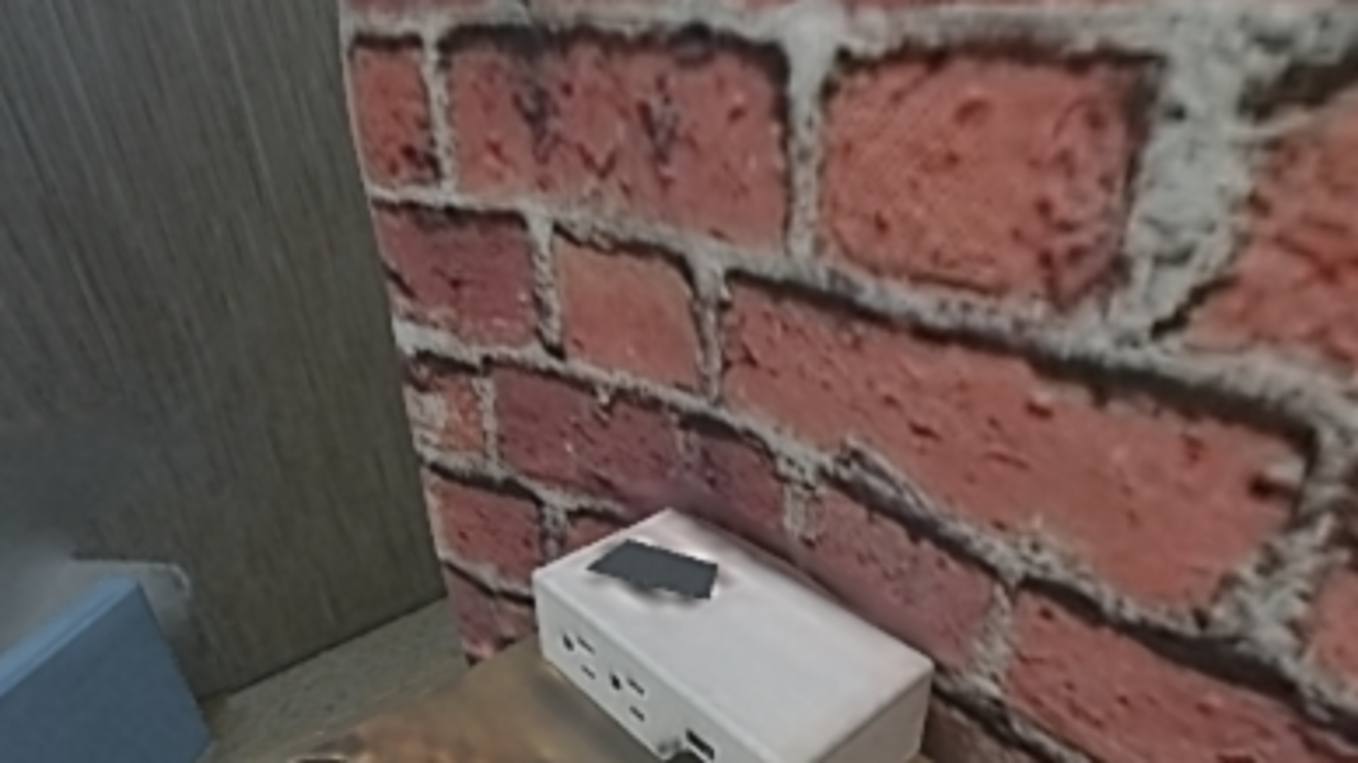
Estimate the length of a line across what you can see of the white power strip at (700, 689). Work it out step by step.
True span ≈ 8.2 cm
Edges: (647, 750), (796, 581)
Apparent span = √((796 − 647)² + (750 − 581)²) = 225 px
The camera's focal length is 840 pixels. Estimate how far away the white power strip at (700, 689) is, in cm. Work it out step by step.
Depth = focal length × true span ÷ apparent span = 840 × 8.2 ÷ 225 = 30.6 cm
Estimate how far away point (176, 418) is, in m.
1.333
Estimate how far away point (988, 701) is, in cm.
29.1
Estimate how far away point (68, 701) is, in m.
1.164
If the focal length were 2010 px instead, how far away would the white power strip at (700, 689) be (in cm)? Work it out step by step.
Depth = focal length × true span ÷ apparent span = 2010 × 8.2 ÷ 225 = 73.3 cm
